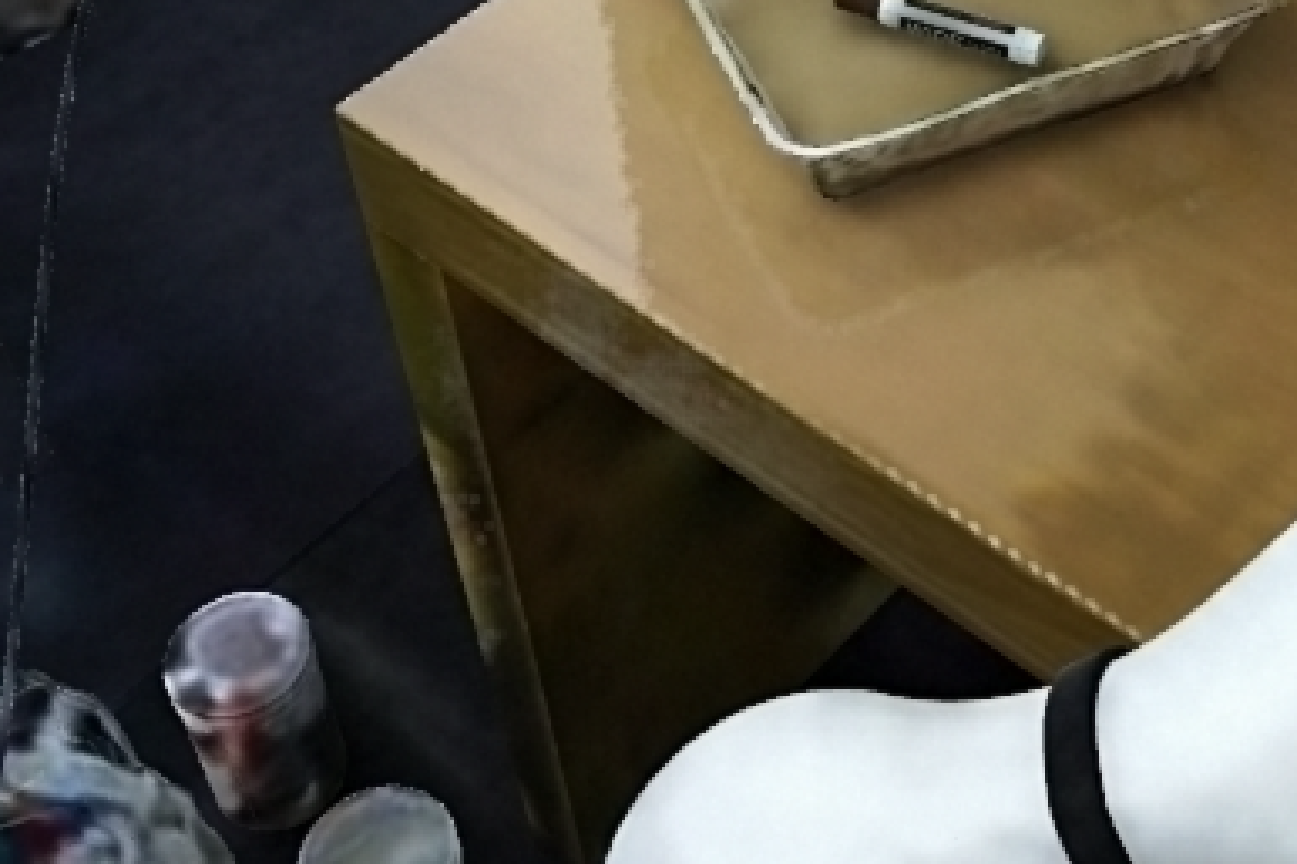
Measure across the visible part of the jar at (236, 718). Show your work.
Actual span ≈ 10.4 cm
Opposite edges: (188, 735), (325, 689)
Apparent span = √((325 − 188)² + (735 − 689)²) = 145 px
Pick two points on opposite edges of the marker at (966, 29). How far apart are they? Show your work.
Actual span ≈ 9.3 cm
Opposite edges: (881, 5), (1044, 52)
Apparent span = √((1044 − 881)² + (52 − 5)²) = 170 px
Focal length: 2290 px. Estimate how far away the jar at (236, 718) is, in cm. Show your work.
Distance = focal length × actual span / apparent span = 2290 × 10.4 / 145 = 164.2 cm
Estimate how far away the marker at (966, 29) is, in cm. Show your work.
Distance = focal length × actual span / apparent span = 2290 × 9.3 / 170 = 125.3 cm
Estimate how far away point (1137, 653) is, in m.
0.51
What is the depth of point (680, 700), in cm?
174.2
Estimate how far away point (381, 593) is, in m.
1.97
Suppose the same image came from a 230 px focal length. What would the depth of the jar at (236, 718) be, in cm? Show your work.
Distance = focal length × actual span / apparent span = 230 × 10.4 / 145 = 16.5 cm
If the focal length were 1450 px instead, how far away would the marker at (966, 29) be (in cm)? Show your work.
Distance = focal length × actual span / apparent span = 1450 × 9.3 / 170 = 79.3 cm
